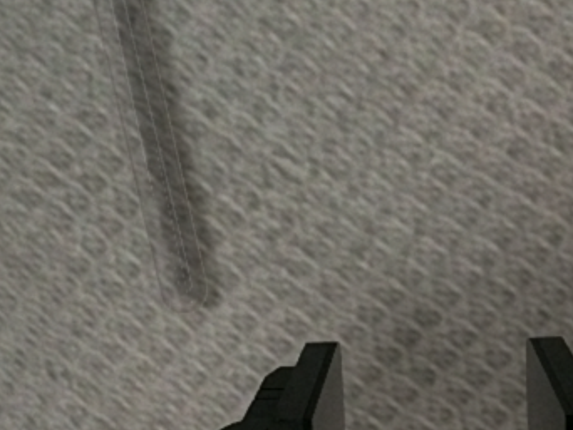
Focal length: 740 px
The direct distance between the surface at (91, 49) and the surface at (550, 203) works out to 140 mm.
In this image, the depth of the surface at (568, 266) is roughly 207 mm.
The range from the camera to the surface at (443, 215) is 211 mm.
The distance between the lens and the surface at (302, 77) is 211 mm.
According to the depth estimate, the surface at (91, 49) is 219 mm from the camera.
